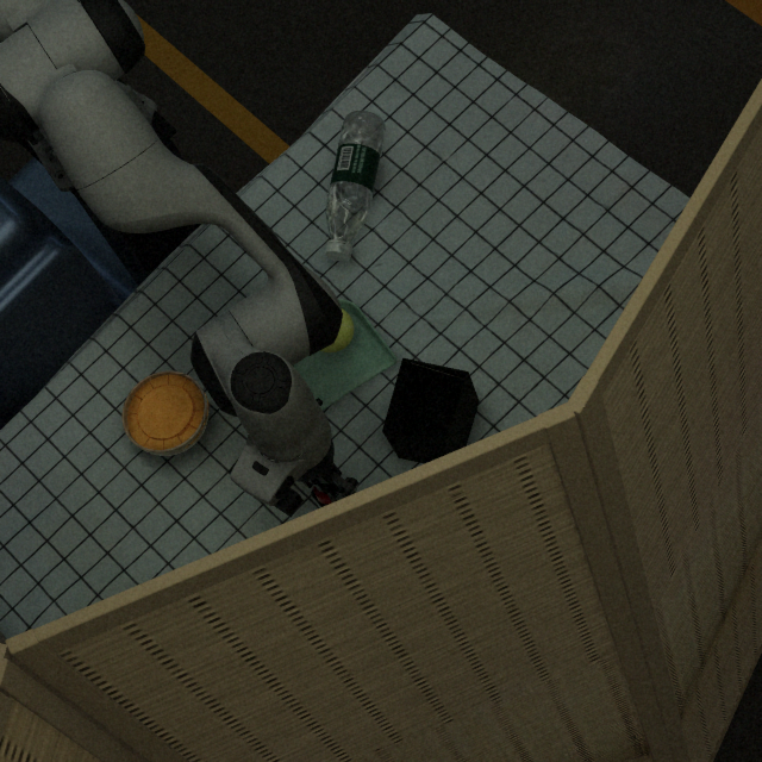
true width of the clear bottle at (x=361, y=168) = 6 centimeters
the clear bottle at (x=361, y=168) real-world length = 19 centimeters
